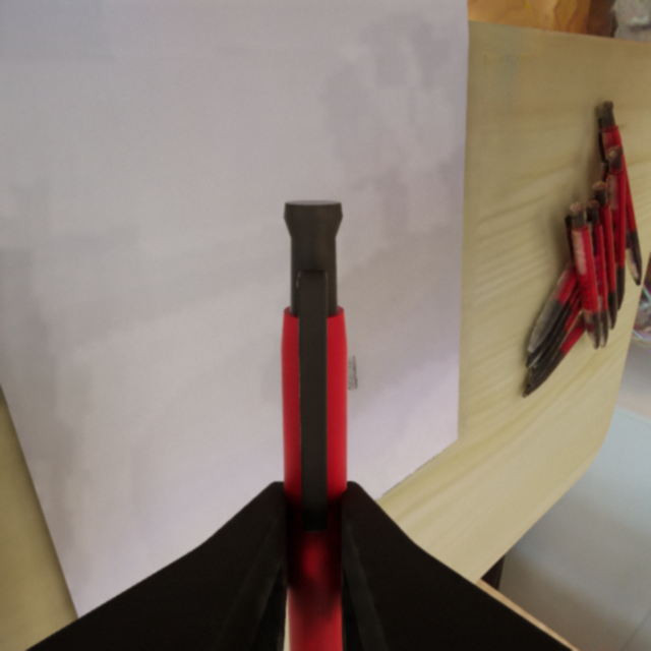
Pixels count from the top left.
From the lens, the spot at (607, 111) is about 0.324 metres away.
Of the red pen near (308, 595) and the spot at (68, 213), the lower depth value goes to the red pen near (308, 595).
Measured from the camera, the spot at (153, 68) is 0.142 metres away.
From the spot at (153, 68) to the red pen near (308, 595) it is 0.135 metres.
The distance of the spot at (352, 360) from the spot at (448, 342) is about 0.079 metres.
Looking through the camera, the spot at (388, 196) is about 0.220 metres away.
